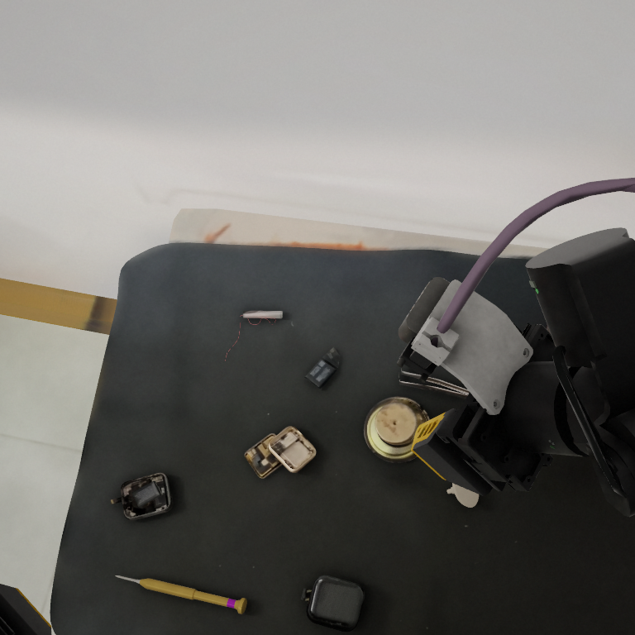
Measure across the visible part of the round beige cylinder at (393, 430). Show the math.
Actual span: about 6.4 cm
Opposite edges: (383, 459), (405, 397)
Span in the image = sqrt((405 - 383)^2 + (459 - 397)^2) = 66 px
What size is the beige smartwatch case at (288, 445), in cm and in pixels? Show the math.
Actual span: about 4.1 cm
Opposite edges: (277, 434), (306, 464)
Span in the image = sqrt((306 - 277)^2 + (464 - 434)^2) = 42 px
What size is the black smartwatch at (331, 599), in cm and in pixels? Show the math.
Actual span: about 4.2 cm
Opposite edges: (324, 626), (338, 578)
Span in the image = sqrt((338 - 324)^2 + (626 - 578)^2) = 50 px
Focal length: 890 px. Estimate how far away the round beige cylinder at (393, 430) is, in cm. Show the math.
Depth = focal length * actual span / span in the image = 890 * 6.4 / 66 = 86.3 cm
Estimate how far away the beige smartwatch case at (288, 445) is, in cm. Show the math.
Depth = focal length * actual span / span in the image = 890 * 4.1 / 42 = 86.9 cm
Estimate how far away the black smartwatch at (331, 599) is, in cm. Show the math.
Depth = focal length * actual span / span in the image = 890 * 4.2 / 50 = 74.8 cm
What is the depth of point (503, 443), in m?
0.553
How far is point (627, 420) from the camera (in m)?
0.414
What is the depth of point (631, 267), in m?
0.441
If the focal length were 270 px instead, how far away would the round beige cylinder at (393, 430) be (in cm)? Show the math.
Depth = focal length * actual span / span in the image = 270 * 6.4 / 66 = 26.2 cm
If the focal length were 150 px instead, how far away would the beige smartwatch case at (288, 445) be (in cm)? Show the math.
Depth = focal length * actual span / span in the image = 150 * 4.1 / 42 = 14.6 cm
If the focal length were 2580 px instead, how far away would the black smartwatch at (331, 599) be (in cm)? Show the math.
Depth = focal length * actual span / span in the image = 2580 * 4.2 / 50 = 216.7 cm
